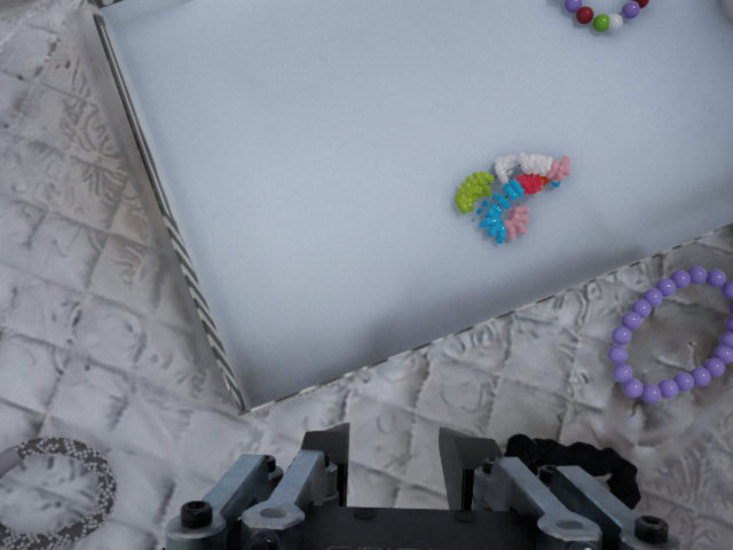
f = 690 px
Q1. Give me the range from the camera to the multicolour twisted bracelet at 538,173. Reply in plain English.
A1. Roughly 358 mm.

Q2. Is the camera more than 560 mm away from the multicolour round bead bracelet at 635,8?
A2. nope

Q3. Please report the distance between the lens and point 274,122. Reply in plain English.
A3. Its depth is about 372 mm.

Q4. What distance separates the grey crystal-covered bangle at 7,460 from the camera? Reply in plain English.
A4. That's 329 mm.

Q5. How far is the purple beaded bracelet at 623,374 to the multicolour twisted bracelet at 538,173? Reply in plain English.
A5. About 110 mm, straight-line.

